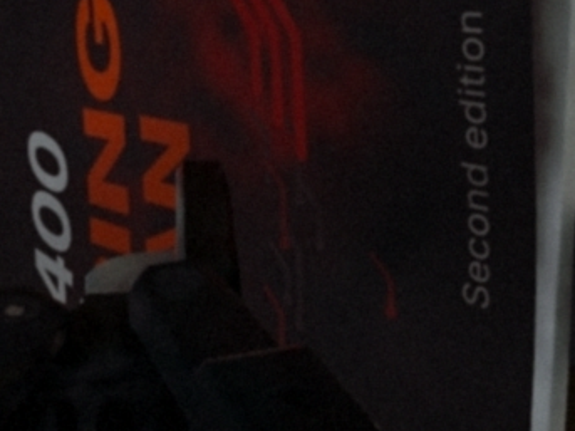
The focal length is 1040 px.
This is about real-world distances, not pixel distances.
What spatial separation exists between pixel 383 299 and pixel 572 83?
0.05 metres

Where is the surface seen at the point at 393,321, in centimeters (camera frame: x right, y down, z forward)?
(1.7, 1.7, 17.1)

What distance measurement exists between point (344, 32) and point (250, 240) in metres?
0.05

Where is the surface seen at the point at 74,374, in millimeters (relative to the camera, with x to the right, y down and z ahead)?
(-23, 17, 113)

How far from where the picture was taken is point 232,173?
0.19m

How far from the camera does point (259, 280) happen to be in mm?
192

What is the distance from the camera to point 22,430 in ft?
0.37

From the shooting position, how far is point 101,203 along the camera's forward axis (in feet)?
0.73

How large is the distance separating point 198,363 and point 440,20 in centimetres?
6.8

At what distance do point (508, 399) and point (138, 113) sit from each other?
9.2 cm

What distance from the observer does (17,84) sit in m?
0.24

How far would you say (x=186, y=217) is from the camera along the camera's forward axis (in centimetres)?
14.1

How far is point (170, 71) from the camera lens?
0.646 feet

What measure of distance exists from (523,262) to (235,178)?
0.06 m

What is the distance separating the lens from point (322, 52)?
167mm

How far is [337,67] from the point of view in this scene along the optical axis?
0.17 metres

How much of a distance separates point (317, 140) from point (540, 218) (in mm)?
41

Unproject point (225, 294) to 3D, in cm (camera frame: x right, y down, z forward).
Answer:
(-0.7, 0.9, 11.8)
